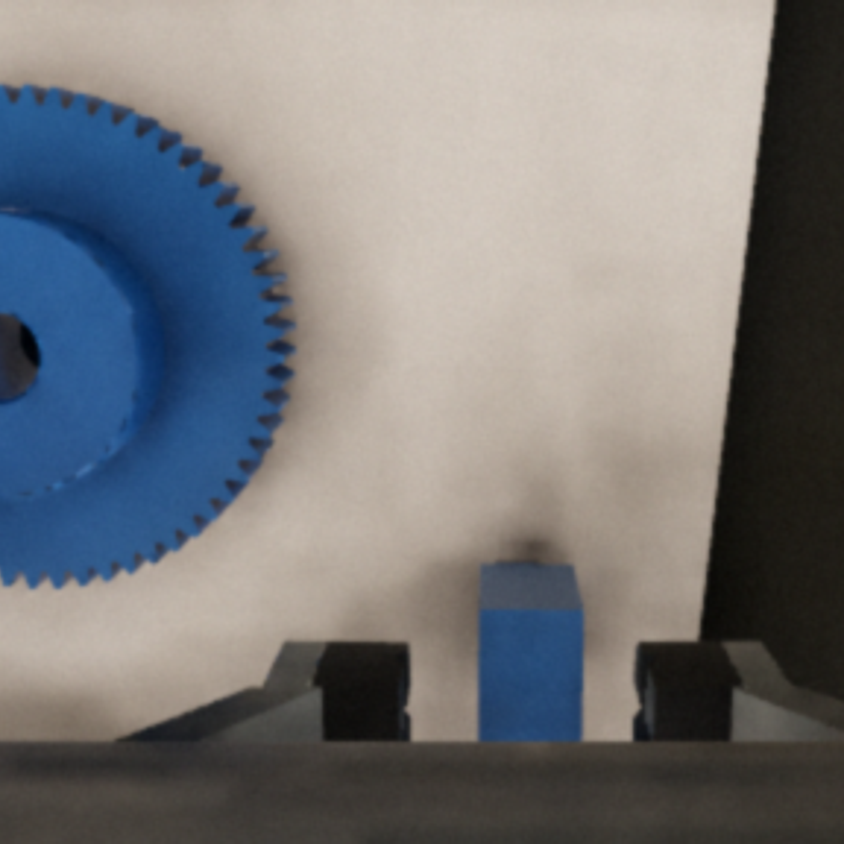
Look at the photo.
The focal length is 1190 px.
What is the depth gap between the gripper fingertips and the spot at column 622, row 274, along the approach direction only?

1.8 cm more.

can u tell if the spot at column 622, row 274 is left or right of gripper

Right!

Is the fingertip distance to the spot at column 575, row 136 shorter than 10 cm? (Y/N)

Y

How far are you from the spot at column 341, row 189? Measure from the fingertips.

The gap is 6.8 cm.

